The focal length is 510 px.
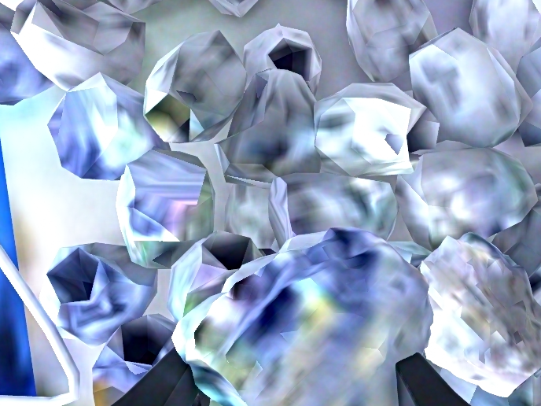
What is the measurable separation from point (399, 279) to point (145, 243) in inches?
4.16

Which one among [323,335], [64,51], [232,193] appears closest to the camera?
[323,335]

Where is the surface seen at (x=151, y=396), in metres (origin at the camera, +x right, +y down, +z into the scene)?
(-0.019, 0.030, 0.080)

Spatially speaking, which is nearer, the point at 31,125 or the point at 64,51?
the point at 64,51

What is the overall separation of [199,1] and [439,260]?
0.16 meters

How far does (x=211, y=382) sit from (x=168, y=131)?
0.10 meters

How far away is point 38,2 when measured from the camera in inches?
6.57

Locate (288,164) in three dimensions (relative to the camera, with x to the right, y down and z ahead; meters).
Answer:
(0.006, -0.012, 0.161)

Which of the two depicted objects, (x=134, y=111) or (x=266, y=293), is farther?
(x=134, y=111)

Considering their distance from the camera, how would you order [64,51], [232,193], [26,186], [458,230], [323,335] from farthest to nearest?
[26,186] → [232,193] → [64,51] → [458,230] → [323,335]

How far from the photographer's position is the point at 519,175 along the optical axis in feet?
0.50

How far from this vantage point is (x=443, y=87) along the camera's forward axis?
15.5 centimetres

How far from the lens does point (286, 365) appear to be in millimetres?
78

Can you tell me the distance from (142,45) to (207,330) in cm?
13.6

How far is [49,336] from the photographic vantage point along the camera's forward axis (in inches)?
6.37

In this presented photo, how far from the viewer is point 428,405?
7.2 centimetres

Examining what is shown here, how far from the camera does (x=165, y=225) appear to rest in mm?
153

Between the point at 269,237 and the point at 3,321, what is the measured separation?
0.11 metres

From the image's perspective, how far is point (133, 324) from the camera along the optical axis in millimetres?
166

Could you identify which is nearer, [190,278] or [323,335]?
[323,335]

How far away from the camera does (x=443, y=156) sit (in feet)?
0.50

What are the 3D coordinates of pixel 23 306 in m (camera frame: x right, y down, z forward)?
(-0.105, 0.044, 0.222)
